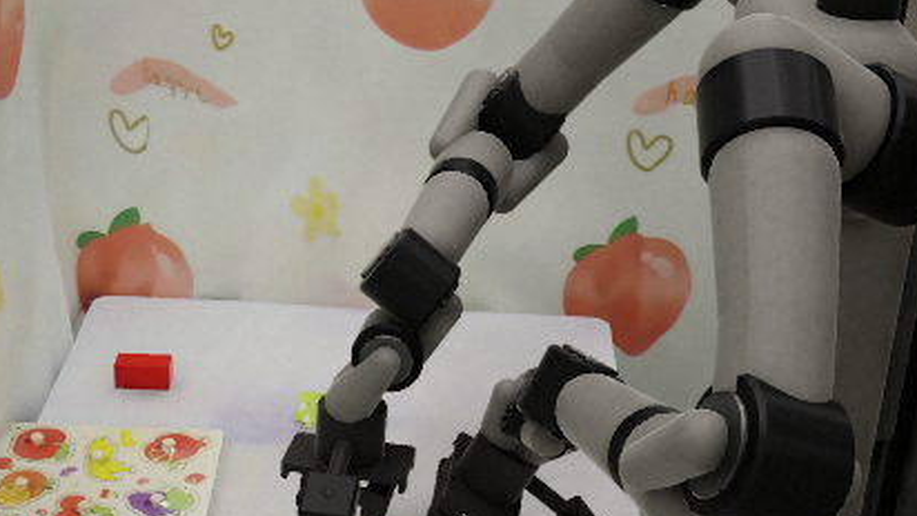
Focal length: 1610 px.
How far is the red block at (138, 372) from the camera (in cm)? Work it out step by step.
Real size ~ 6.1 cm
Endpoints: (113, 372), (173, 372)
Apparent size = 173 - 113 = 60 px
Depth = focal length * real size / apparent size = 1610 * 6.1 / 60 = 163.7 cm
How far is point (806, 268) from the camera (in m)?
0.925
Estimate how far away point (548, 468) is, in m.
1.516
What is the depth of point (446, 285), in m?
1.233
